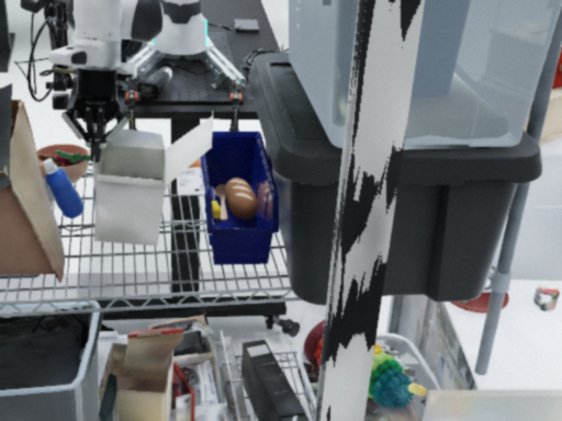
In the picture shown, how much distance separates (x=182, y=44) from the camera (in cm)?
225.8

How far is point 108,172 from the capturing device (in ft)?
5.351

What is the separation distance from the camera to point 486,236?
1377mm

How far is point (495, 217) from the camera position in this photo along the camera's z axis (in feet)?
4.464

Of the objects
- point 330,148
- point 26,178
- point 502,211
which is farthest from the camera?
point 26,178

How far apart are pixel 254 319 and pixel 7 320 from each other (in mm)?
1140

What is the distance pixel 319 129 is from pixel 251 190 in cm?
35.5

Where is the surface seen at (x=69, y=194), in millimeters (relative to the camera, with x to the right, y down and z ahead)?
(-415, -31, 1605)

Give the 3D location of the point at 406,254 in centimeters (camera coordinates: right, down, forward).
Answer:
(21.6, 7.7, 140.5)

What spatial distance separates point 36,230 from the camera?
1387mm

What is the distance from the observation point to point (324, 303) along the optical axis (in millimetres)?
1407

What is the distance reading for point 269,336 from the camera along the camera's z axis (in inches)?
99.50

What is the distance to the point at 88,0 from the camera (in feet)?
4.824

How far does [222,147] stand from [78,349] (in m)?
0.514

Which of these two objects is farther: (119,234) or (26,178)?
(119,234)

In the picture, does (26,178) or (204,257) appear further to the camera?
(204,257)

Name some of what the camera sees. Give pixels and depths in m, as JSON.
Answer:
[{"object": "toy bread loaf", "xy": [243, 204], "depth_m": 1.631}, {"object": "white cardboard box", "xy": [130, 155], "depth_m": 1.614}, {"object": "blue detergent bottle", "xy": [65, 201], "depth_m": 1.605}]

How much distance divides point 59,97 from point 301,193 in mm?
1090
